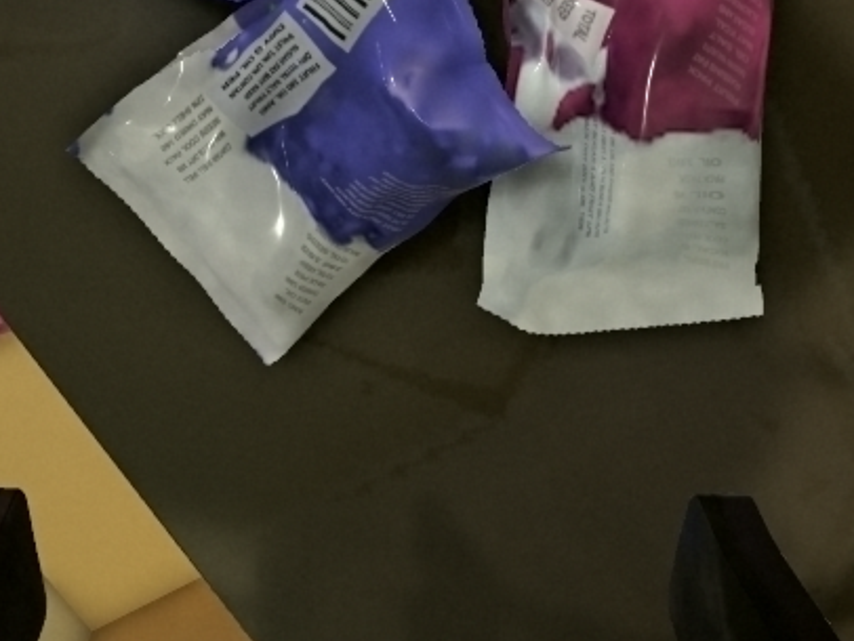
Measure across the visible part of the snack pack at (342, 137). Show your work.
Real span ≈ 6.7 cm
Edges: (238, 8), (418, 230)
Apparent span = √((418 - 238)² + (230 - 8)²) = 286 px
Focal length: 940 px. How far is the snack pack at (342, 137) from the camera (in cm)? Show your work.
Depth = focal length · real span / apparent span = 940 · 6.7 / 286 = 22.0 cm
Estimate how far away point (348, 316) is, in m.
0.257
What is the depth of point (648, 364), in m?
0.265
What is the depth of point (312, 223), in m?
0.228
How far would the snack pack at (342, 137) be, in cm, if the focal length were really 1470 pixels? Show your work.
Depth = focal length · real span / apparent span = 1470 · 6.7 / 286 = 34.4 cm
